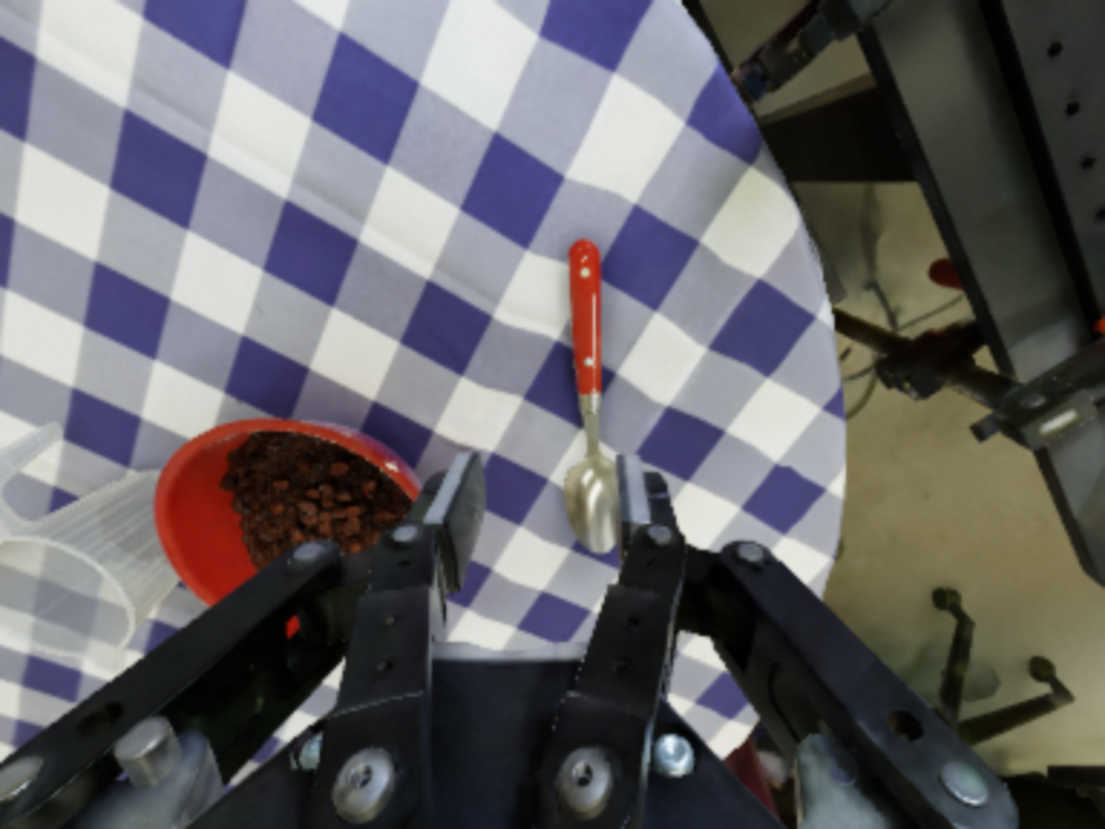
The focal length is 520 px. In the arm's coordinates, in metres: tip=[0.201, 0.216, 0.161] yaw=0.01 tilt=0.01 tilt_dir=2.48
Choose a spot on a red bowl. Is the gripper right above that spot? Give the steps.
Red bowl: at (214, 565)
Going straight down, the gripper lands at: (572, 337)
Error right in the image: about -0.222 m
Error up in the image: about -0.134 m
Image right, in the arm's axes = (cos(yaw), sin(yaw)) = (cos(0.01), sin(0.01)) = (1.000, 0.010)
Image up, in the arm's axes = (-sin(yaw), cos(yaw)) = (-0.010, 1.000)
Move = error right * image right + error up * image up = -0.222 * (1.000, 0.010) + (-0.134) * (-0.010, 1.000) = (-0.221, -0.136) m
Goal = tip + move = (0.201, 0.216) + (-0.221, -0.136) = (-0.020, 0.080) m
Distance to move = sqrt((-0.221)^2 + (-0.136)^2) = 0.259 m
Lined up (within 0.02 m)? 0.259 >= 0.02, so no
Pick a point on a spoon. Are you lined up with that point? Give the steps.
Spoon: at (588, 525)
Going straight down, the gripper lands at: (572, 337)
Error right in the image: about 0.009 m
Error up in the image: about -0.122 m
Image right, in the arm's axes = (cos(yaw), sin(yaw)) = (cos(0.01), sin(0.01)) = (1.000, 0.010)
Image up, in the arm's axes = (-sin(yaw), cos(yaw)) = (-0.010, 1.000)
Move = error right * image right + error up * image up = 0.009 * (1.000, 0.010) + (-0.122) * (-0.010, 1.000) = (0.010, -0.122) m
Goal = tip + move = (0.201, 0.216) + (0.010, -0.122) = (0.211, 0.094) m
Distance to move = sqrt(0.010^2 + (-0.122)^2) = 0.122 m
Lined up (within 0.02 m)? 0.122 >= 0.02, so no
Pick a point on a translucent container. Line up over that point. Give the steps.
Translucent container: at (116, 554)
Going straight down, the gripper lands at: (572, 337)
Error right in the image: about -0.243 m
Error up in the image: about -0.099 m
Image right, in the arm's axes = (cos(yaw), sin(yaw)) = (cos(0.01), sin(0.01)) = (1.000, 0.010)
Image up, in the arm's axes = (-sin(yaw), cos(yaw)) = (-0.010, 1.000)
Move = error right * image right + error up * image up = -0.243 * (1.000, 0.010) + (-0.099) * (-0.010, 1.000) = (-0.242, -0.101) m
Goal = tip + move = (0.201, 0.216) + (-0.242, -0.101) = (-0.041, 0.115) m
Distance to move = sqrt((-0.242)^2 + (-0.101)^2) = 0.262 m
Already lined up (within 0.02 m)? 0.262 >= 0.02, so no
